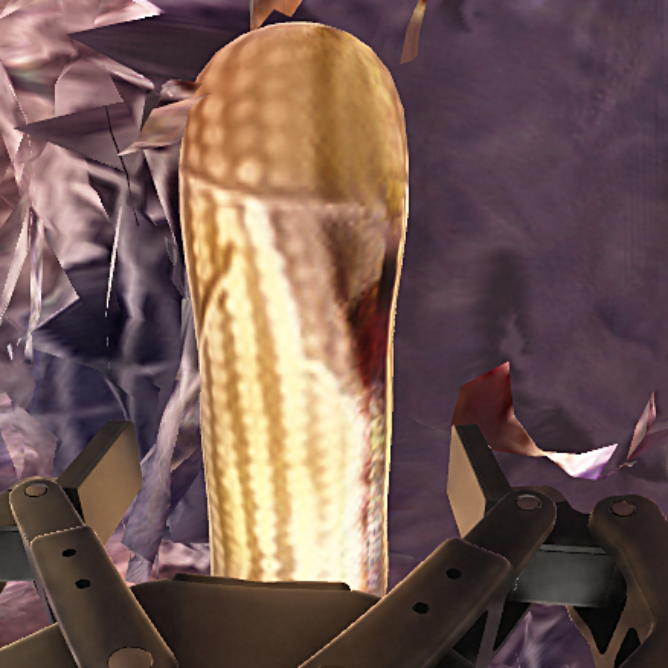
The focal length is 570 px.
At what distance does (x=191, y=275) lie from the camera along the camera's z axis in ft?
0.44

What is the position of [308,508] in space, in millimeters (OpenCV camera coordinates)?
(-6, 47, 149)

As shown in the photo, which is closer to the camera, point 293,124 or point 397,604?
point 397,604

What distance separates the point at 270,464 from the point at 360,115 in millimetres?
88

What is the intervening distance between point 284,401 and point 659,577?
9.1 centimetres

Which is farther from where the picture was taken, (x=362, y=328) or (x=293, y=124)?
(x=362, y=328)

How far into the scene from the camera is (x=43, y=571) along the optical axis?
0.08 m

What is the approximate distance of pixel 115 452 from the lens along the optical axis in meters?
0.14

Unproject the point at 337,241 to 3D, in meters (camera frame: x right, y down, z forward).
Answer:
(0.001, -0.020, 0.122)

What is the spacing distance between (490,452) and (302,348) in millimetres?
51

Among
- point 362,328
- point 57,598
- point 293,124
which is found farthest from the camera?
point 362,328

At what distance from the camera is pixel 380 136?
4.66 inches

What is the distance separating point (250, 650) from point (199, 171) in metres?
0.10

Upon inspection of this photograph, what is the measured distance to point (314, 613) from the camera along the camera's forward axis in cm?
8.2

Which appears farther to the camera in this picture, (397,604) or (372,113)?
(372,113)

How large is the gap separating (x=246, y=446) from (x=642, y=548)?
9.5 cm

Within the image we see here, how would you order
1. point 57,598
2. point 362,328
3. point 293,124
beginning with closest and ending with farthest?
1. point 57,598
2. point 293,124
3. point 362,328

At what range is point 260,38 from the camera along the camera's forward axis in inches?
4.54

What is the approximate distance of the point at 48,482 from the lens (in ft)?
0.35

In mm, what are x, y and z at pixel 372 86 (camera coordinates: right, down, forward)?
(9, -54, 117)

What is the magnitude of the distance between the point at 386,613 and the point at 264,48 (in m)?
0.11

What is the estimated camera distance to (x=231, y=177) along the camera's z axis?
11.7 cm

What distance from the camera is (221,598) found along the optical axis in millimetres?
84
